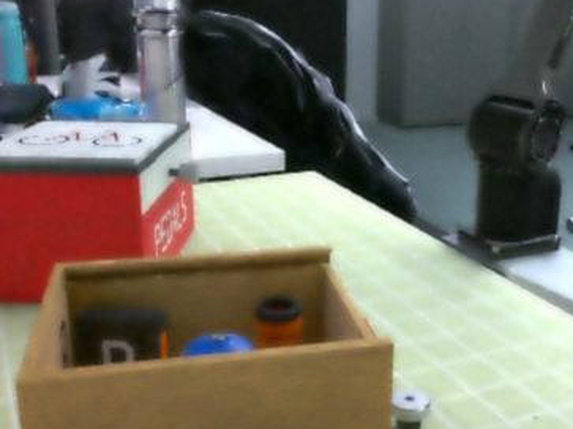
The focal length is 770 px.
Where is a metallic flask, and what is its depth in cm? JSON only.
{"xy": [157, 52], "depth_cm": 137.3}
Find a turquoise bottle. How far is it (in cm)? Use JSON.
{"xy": [7, 55], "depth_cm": 158.7}
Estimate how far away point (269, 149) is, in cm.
137.8
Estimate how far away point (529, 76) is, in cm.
84.3
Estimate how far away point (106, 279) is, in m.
0.506
